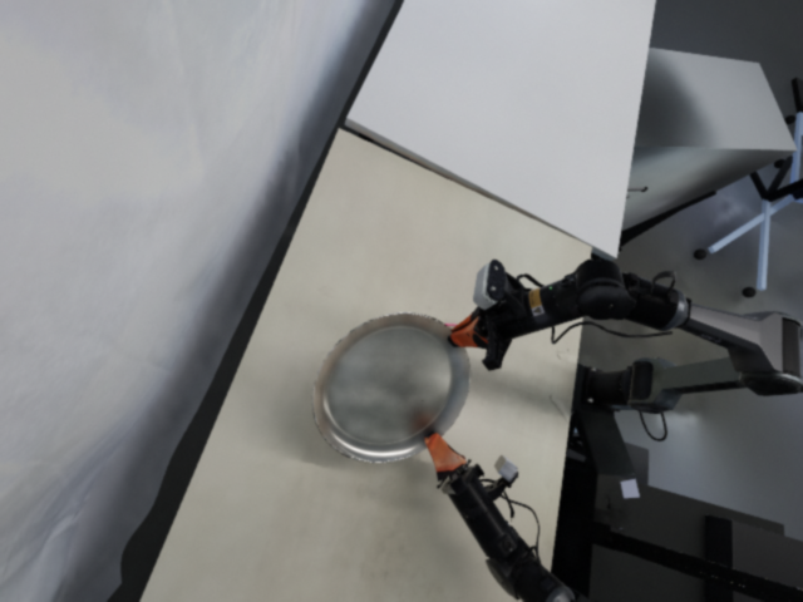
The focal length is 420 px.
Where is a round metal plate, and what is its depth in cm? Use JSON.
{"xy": [394, 363], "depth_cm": 66.2}
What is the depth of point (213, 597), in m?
0.649
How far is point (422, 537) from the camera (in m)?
0.769
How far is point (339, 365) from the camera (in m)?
0.632
